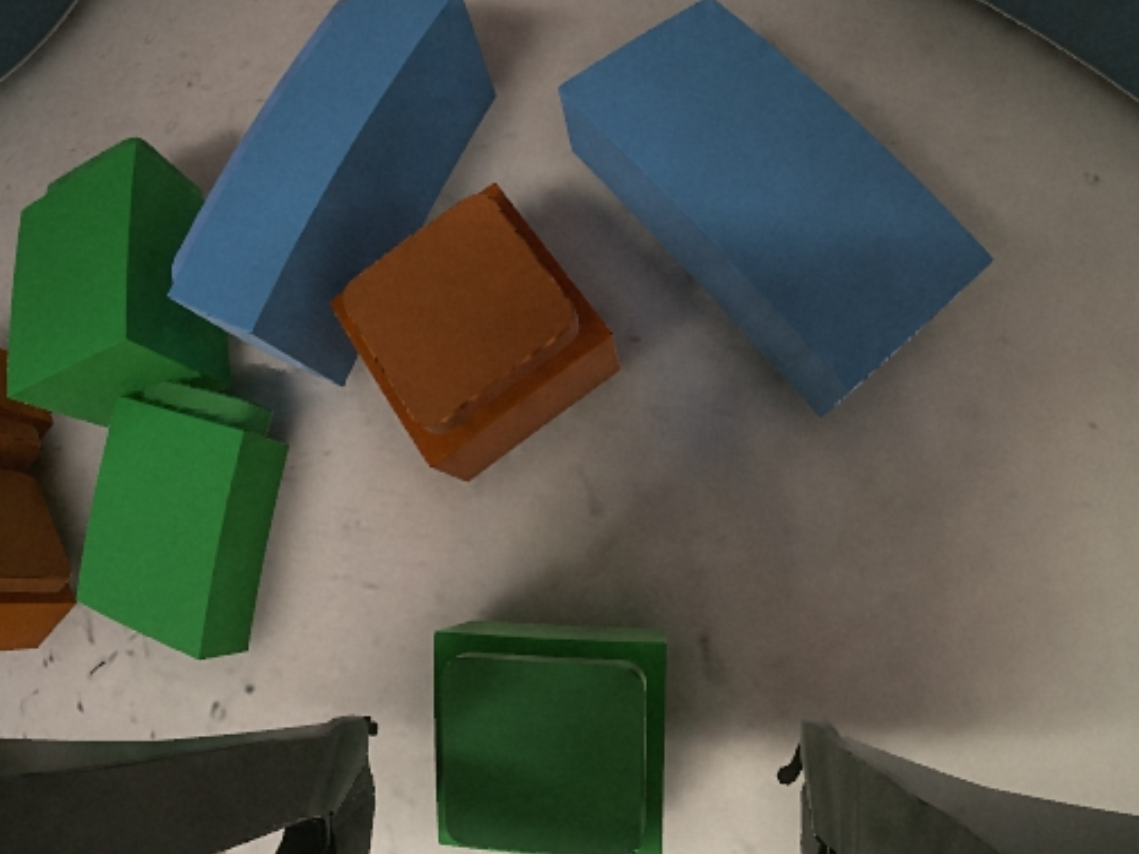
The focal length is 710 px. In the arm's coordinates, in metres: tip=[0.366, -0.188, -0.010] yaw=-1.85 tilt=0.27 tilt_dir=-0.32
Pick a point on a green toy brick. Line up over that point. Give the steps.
Green toy brick: pixel (581, 710)
Where the gripper would land: (582, 777)
Error right in the picture ~ 0.000 m
Error up in the picture ~ 0.008 m
Picture right, in the arm's axes = (cos(yaw), sin(yaw)) = (cos(-1.85), sin(-1.85)) = (-0.276, -0.961)
Picture up, in the arm's axes = (-sin(yaw), cos(yaw)) = (0.961, -0.276)
Move = error right * picture right + error up * picture up = 0.000 * (-0.276, -0.961) + 0.008 * (0.961, -0.276) = (0.008, -0.002) m
Goal = tip + move = (0.366, -0.188) + (0.008, -0.002) = (0.374, -0.190) m
Distance to move = sqrt(0.008**2 + (-0.002)**2) = 0.008 m
Lined up before the move (within 0.02 m)? 0.008 < 0.02, so yes
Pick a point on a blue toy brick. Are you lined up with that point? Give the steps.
Blue toy brick: pixel (749, 143)
Where the gripper would land: (582, 777)
Error right in the picture ~ 0.023 m
Error up in the picture ~ 0.088 m
Picture right, in the arm's axes = (cos(yaw), sin(yaw)) = (cos(-1.85), sin(-1.85)) = (-0.276, -0.961)
Picture up, in the arm's axes = (-sin(yaw), cos(yaw)) = (0.961, -0.276)
Move = error right * picture right + error up * picture up = 0.023 * (-0.276, -0.961) + 0.088 * (0.961, -0.276) = (0.078, -0.046) m
Goal = tip + move = (0.366, -0.188) + (0.078, -0.046) = (0.444, -0.234) m
Distance to move = sqrt(0.078**2 + (-0.046)**2) = 0.091 m
Lined up (within 0.02 m)? 0.091 >= 0.02, so no
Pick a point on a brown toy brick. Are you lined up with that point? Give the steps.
Brown toy brick: pixel (482, 371)
Where the gripper would land: (582, 777)
Error right in the picture ~ -0.014 m
Error up in the picture ~ 0.052 m
Picture right, in the arm's axes = (cos(yaw), sin(yaw)) = (cos(-1.85), sin(-1.85)) = (-0.276, -0.961)
Picture up, in the arm's axes = (-sin(yaw), cos(yaw)) = (0.961, -0.276)
Move = error right * picture right + error up * picture up = -0.014 * (-0.276, -0.961) + 0.052 * (0.961, -0.276) = (0.054, -0.001) m
Goal = tip + move = (0.366, -0.188) + (0.054, -0.001) = (0.420, -0.189) m
Distance to move = sqrt(0.054**2 + (-0.001)**2) = 0.054 m
Lined up (within 0.02 m)? 0.054 >= 0.02, so no
